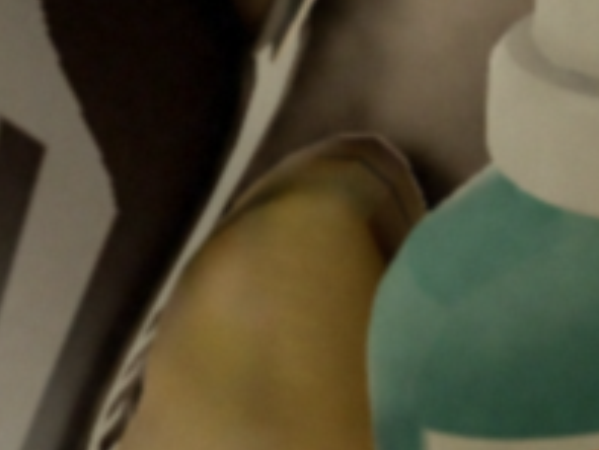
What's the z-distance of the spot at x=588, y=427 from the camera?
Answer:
The camera is 6.0 cm from the spot at x=588, y=427.
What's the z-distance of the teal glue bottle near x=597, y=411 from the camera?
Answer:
The camera is 5.9 cm from the teal glue bottle near x=597, y=411.
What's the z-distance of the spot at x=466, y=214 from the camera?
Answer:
The camera is 6.2 cm from the spot at x=466, y=214.
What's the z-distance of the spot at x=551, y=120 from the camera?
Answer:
The camera is 5.0 cm from the spot at x=551, y=120.
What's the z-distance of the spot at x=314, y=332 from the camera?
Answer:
The camera is 8.6 cm from the spot at x=314, y=332.
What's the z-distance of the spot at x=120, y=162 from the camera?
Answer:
The camera is 7.7 cm from the spot at x=120, y=162.
